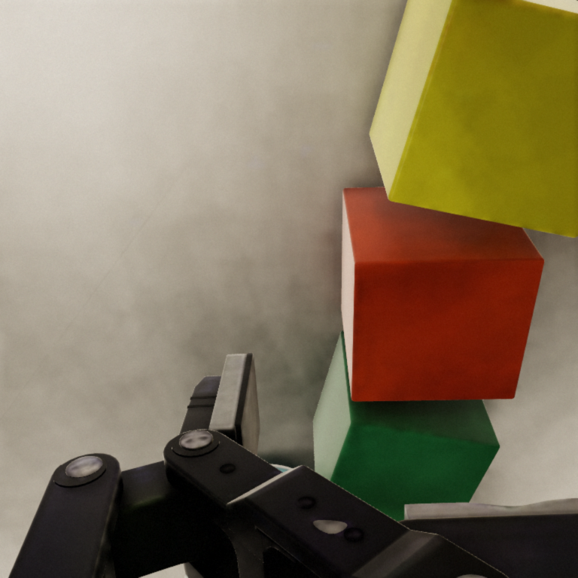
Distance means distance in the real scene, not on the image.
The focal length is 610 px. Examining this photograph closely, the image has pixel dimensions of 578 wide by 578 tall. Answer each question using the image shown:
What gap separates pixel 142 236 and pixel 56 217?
29 millimetres

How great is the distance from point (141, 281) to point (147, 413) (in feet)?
0.22

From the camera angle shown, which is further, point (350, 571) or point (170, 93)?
point (170, 93)

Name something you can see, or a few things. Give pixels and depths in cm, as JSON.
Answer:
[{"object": "red block", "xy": [446, 329], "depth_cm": 17.0}]

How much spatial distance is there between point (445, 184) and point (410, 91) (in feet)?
0.08

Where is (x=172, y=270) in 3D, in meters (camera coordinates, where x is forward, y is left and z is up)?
(0.219, 0.042, 0.007)

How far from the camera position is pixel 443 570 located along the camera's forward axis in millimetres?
69

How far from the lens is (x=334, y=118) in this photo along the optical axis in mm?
188

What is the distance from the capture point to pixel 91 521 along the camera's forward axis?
0.299 ft

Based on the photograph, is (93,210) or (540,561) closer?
(540,561)

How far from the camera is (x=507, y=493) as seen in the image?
11.12 inches

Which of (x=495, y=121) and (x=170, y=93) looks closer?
(x=495, y=121)

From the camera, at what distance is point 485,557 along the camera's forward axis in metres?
0.08

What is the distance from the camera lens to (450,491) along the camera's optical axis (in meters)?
0.21

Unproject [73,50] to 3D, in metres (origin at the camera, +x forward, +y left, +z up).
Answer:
(0.178, 0.063, 0.069)

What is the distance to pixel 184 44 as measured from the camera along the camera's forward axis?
17.7 cm

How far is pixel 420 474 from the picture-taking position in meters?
0.20
